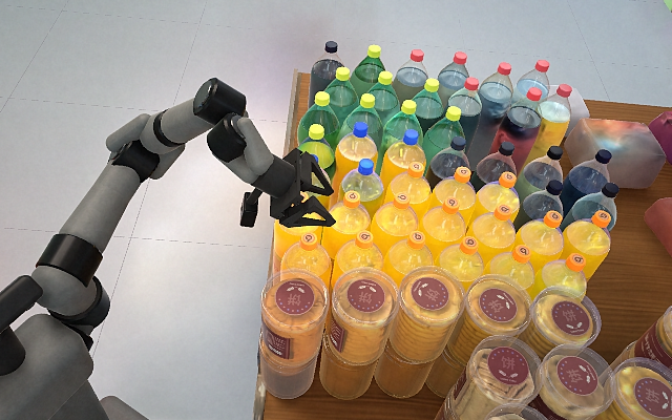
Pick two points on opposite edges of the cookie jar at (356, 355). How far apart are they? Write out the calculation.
Actual size ≈ 10.7 cm
Edges: (322, 346), (377, 361)
Apparent size = √((377 - 322)² + (361 - 346)²) = 57 px
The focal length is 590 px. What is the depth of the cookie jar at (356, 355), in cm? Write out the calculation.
Depth = focal length · actual size / apparent size = 590 · 10.7 / 57 = 110.8 cm
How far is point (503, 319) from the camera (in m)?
0.985
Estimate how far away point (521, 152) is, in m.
1.455
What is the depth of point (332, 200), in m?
1.391
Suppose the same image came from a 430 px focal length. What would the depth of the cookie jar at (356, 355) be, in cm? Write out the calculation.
Depth = focal length · actual size / apparent size = 430 · 10.7 / 57 = 80.7 cm
